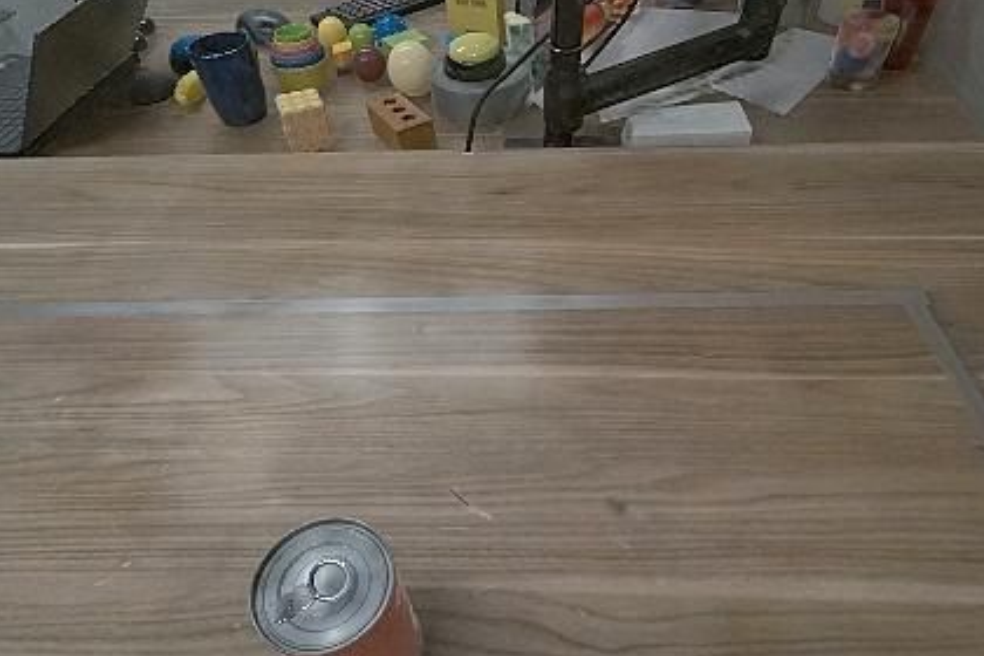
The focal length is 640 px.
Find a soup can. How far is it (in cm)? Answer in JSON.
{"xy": [376, 640], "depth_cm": 29.4}
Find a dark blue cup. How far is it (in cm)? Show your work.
Pixel: (221, 78)
Edges: (214, 33), (253, 123)
Apparent size = sqrt((253 - 214)^2 + (123 - 33)^2) = 98 px
Physical size ≈ 13.1 cm
Depth = focal length * physical size / apparent size = 640 * 13.1 / 98 = 85.6 cm
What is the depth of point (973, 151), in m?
0.688
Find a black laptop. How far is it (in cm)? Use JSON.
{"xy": [64, 59], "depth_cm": 83.0}
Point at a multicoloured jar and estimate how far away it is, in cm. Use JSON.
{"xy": [861, 38], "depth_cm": 84.6}
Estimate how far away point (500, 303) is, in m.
0.565
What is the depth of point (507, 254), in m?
0.610
